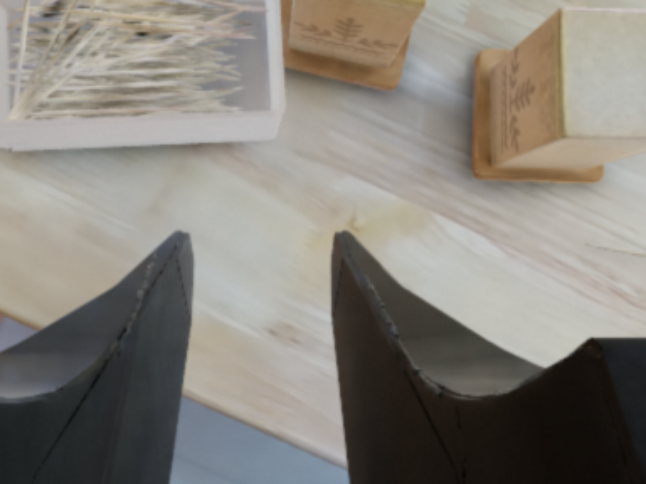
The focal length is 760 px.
**What is the direct line distance between the spot at (342, 459) and the spot at (564, 264) (cm)?**
It's about 13 centimetres.

**So how far away from us is the spot at (342, 459) in this picture (cm)?**
The spot at (342, 459) sits about 32 centimetres away.

**Along the viewing direction, how far away is the spot at (564, 264) (cm)?**
It's roughly 33 centimetres from the lens.

**Camera-to-spot at (244, 345) range (cm)?**
Around 32 centimetres.

**The spot at (446, 110) — depth (cm)?**
Its depth is about 32 centimetres.

**distance from camera to the spot at (476, 96) (cm)?**
Depth: 32 centimetres.

